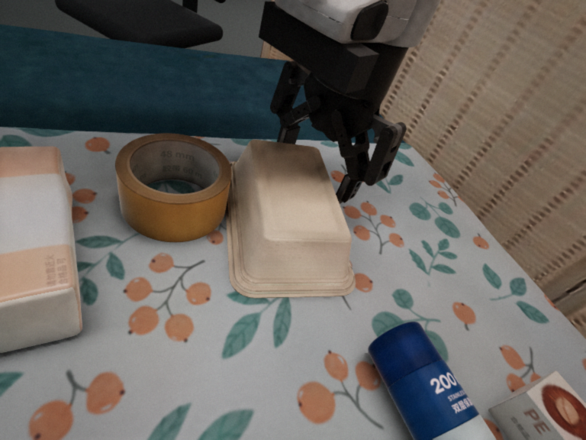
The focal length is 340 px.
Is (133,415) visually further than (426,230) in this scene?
No

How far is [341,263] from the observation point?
1.006 ft

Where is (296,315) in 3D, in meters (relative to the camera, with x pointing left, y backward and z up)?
(-0.003, -0.291, -0.081)

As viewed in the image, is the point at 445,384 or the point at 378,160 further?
the point at 378,160

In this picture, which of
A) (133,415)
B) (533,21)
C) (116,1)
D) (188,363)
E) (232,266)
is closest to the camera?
(133,415)

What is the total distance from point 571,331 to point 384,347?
0.256m

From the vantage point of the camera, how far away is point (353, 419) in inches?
9.65

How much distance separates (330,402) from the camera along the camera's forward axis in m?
0.249

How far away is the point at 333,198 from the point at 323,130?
0.233ft

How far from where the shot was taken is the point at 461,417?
0.218 meters

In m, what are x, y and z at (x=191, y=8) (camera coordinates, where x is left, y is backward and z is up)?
(0.454, -1.528, 0.940)

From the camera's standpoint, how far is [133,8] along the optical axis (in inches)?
52.53

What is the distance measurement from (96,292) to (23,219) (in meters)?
0.072

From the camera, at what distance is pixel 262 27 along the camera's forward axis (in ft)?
0.856

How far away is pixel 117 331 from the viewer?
245 millimetres

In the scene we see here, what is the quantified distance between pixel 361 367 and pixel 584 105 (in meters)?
0.487

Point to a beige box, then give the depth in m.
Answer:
(271, 203), 0.304 m

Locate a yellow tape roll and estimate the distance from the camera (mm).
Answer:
(176, 149), 339 mm

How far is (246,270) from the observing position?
0.965ft
